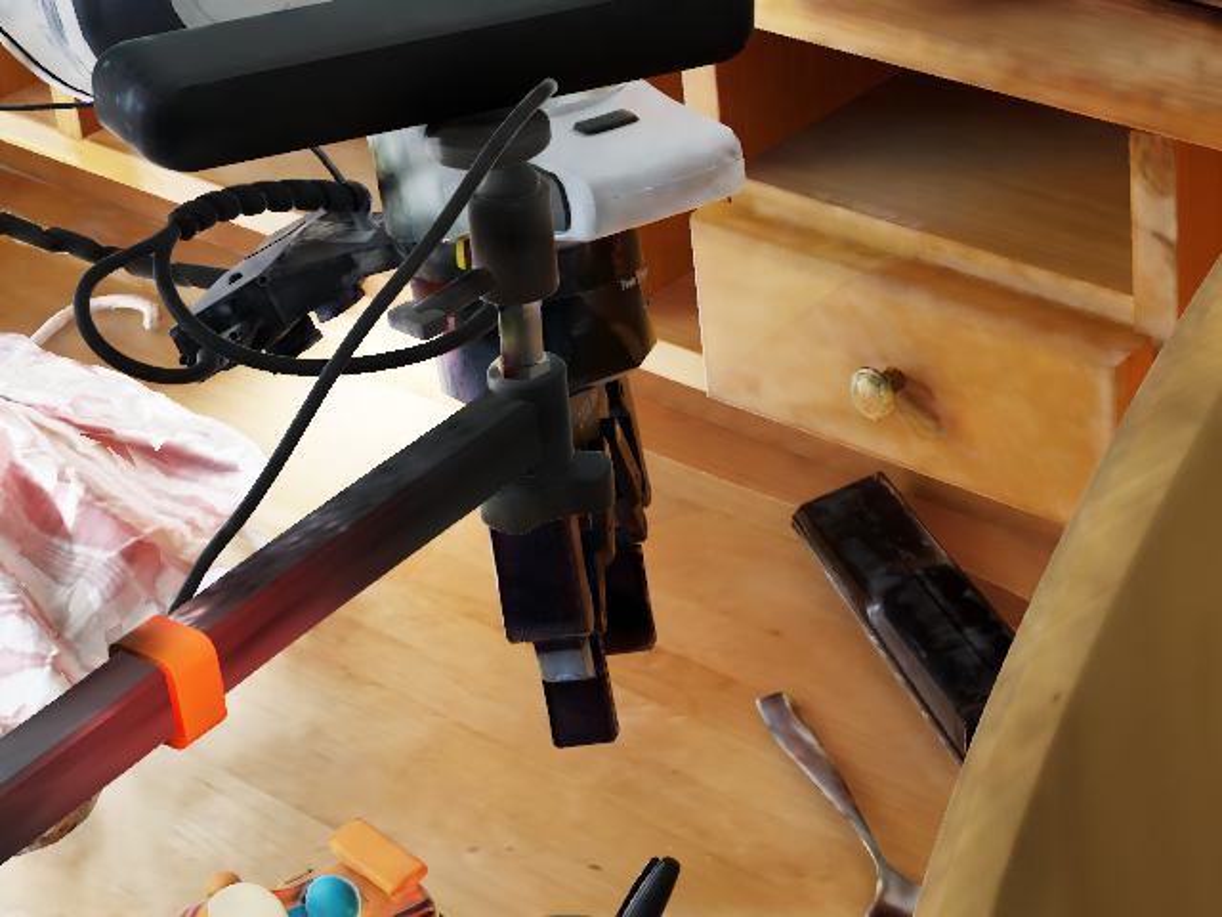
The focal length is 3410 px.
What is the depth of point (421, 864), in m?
1.273
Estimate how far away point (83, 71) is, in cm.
105.6
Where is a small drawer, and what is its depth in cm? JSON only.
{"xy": [862, 365], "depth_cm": 129.3}
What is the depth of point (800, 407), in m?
1.329
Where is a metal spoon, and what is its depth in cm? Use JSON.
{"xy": [904, 896], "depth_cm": 132.3}
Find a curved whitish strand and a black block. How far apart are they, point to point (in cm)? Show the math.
Curved whitish strand: pixel (142, 304), depth ≈ 181.2 cm
Black block: pixel (913, 570), depth ≈ 146.7 cm
Gap in the image plane ≈ 40.0 cm
Depth gap = 181.2 - 146.7 = 34.5 cm
Total distance = √(gap in the image plane² + depth gap²) = √(40.0² + 34.5²) = 52.8 cm
